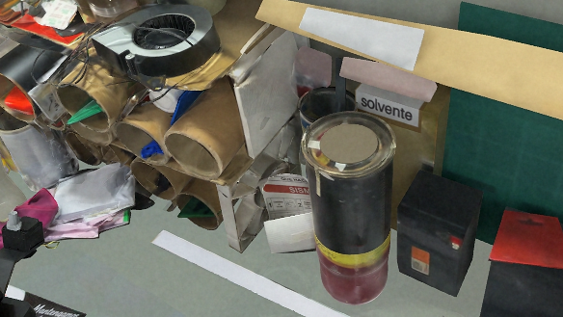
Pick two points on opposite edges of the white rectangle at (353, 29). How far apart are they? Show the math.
Physical size ≈ 14.2 cm
Edge pixels: (304, 13), (419, 51)
Size in pixels = √((419 - 304)² + (51 - 13)²) = 121 px
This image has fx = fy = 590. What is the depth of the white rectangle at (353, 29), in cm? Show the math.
Depth = focal length × physical size / size in pixels = 590 × 14.2 / 121 = 69.2 cm
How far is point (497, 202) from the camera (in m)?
0.819
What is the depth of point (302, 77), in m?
0.815
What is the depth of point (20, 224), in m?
0.528
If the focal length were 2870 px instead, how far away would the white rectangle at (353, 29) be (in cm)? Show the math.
Depth = focal length × physical size / size in pixels = 2870 × 14.2 / 121 = 336.8 cm
